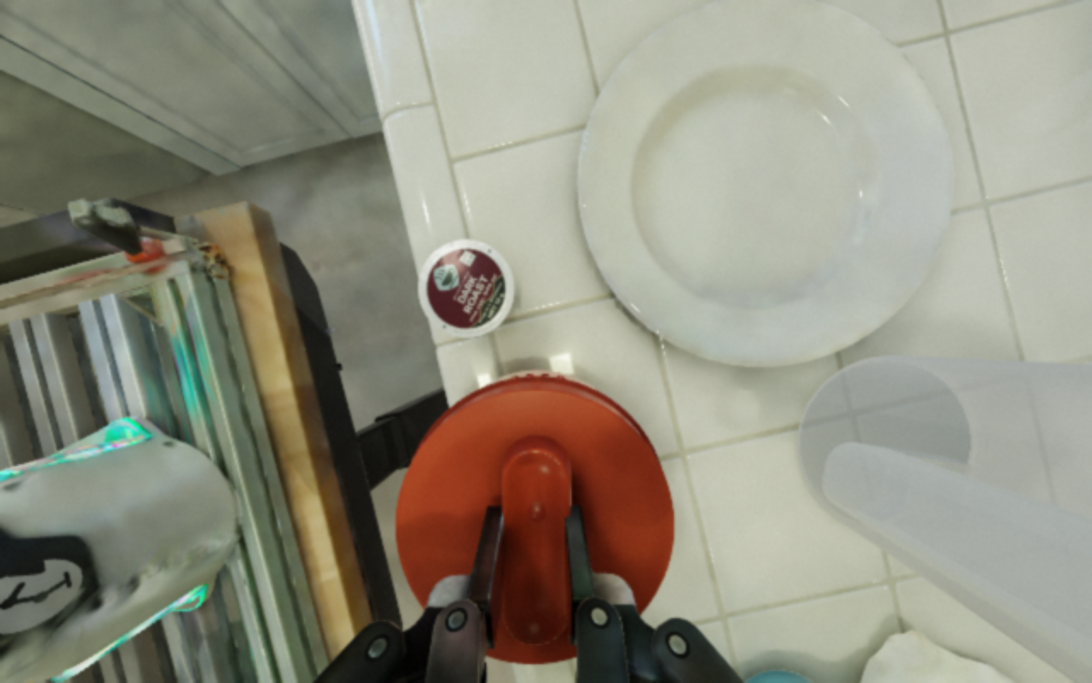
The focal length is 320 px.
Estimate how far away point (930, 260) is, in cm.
18.0
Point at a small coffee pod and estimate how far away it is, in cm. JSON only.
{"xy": [475, 306], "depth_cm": 16.5}
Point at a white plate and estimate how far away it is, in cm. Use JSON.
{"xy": [775, 214], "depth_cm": 19.8}
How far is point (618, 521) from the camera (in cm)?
13.5
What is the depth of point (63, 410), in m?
0.305
